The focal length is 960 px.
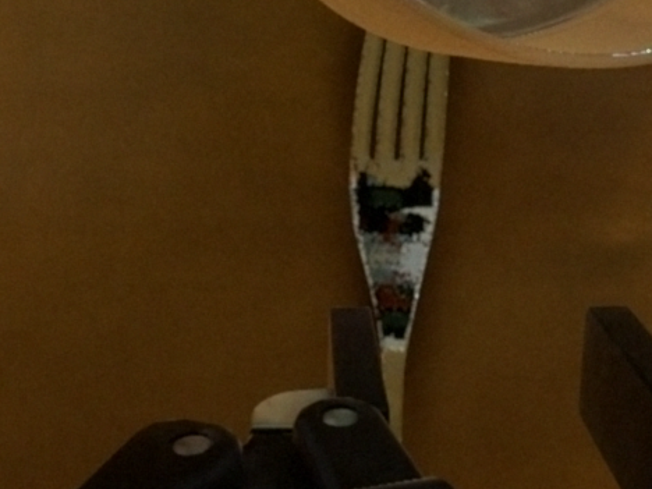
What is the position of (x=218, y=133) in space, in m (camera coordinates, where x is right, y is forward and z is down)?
(-0.025, 0.221, -0.026)

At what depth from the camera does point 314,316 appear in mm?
237

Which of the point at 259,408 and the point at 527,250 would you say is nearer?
the point at 259,408

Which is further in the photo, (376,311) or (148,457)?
(376,311)

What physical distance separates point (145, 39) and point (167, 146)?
0.98 inches

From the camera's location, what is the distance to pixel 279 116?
0.722ft

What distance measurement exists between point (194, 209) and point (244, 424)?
5.7cm

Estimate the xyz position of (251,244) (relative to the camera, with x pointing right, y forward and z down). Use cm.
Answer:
(-1.8, 23.0, 0.0)

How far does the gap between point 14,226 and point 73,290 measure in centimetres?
2.0

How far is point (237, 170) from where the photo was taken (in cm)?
22.4

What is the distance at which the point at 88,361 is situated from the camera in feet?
0.780

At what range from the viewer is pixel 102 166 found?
0.222 m

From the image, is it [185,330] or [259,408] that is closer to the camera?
[259,408]

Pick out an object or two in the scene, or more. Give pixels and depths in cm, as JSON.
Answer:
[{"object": "metal fork", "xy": [390, 185], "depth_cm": 22.4}]

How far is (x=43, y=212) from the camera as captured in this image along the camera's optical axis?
22.5 cm

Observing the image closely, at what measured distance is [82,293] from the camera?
23.2cm

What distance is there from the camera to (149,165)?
0.730ft

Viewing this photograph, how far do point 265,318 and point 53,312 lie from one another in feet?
0.166
